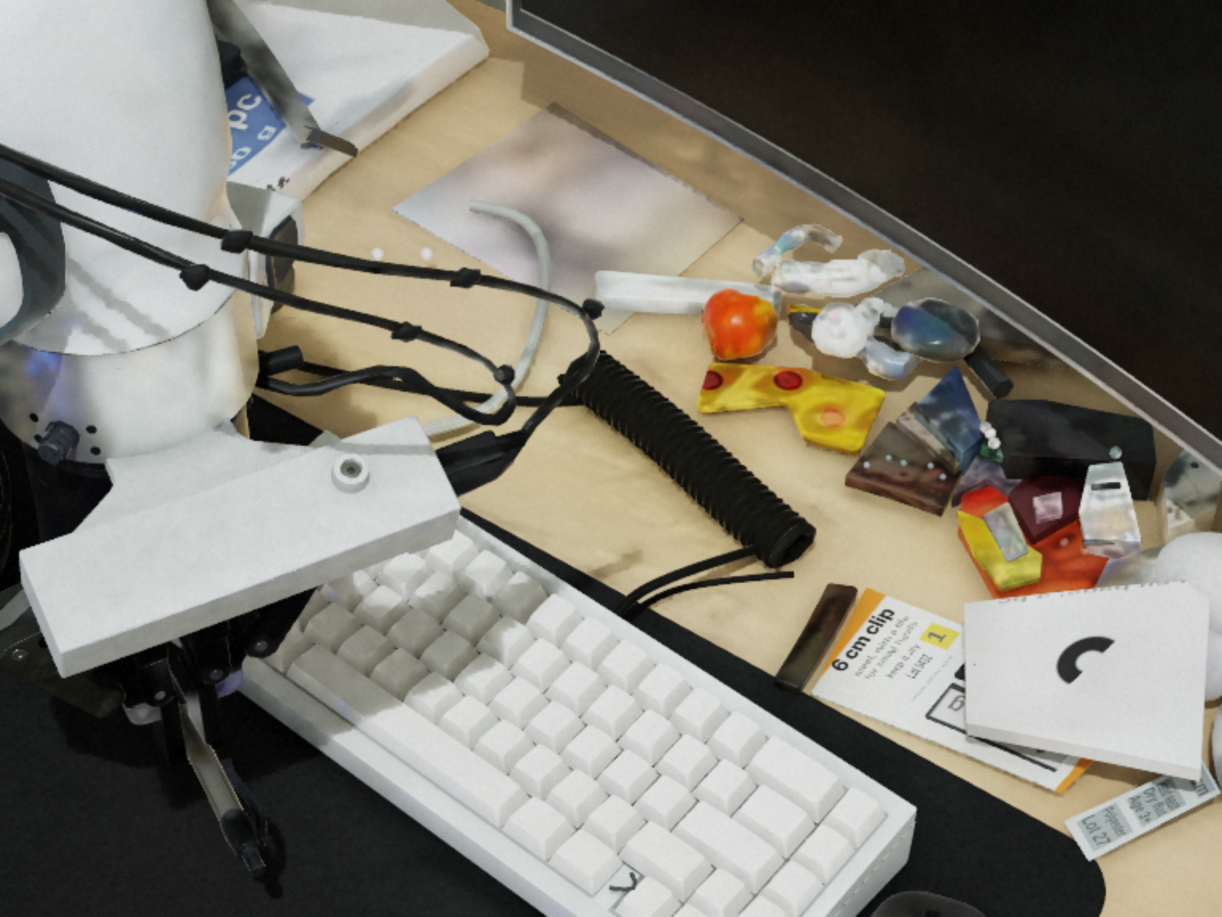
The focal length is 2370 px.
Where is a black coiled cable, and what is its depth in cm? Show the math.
Pixel: (608, 400)
Endpoints: (676, 481), (714, 438)
Apparent span = √((714 - 676)² + (481 - 438)²) = 57 px
Real span ≈ 2.6 cm
Distance = focal length · real span / apparent span = 2370 · 2.6 / 57 = 108.1 cm
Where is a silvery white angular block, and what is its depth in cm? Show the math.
Pixel: (1108, 513)
Endpoints: (1080, 517), (1132, 504)
Apparent span = √((1132 - 1080)² + (517 - 504)²) = 54 px
Real span ≈ 2.3 cm
Distance = focal length · real span / apparent span = 2370 · 2.3 / 54 = 100.9 cm
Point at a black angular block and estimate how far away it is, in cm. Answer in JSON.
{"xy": [1055, 443], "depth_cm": 107.2}
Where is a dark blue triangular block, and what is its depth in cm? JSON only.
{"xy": [958, 409], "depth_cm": 109.6}
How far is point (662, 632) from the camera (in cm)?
101.2
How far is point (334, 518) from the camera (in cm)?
73.9
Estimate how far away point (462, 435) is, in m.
1.105
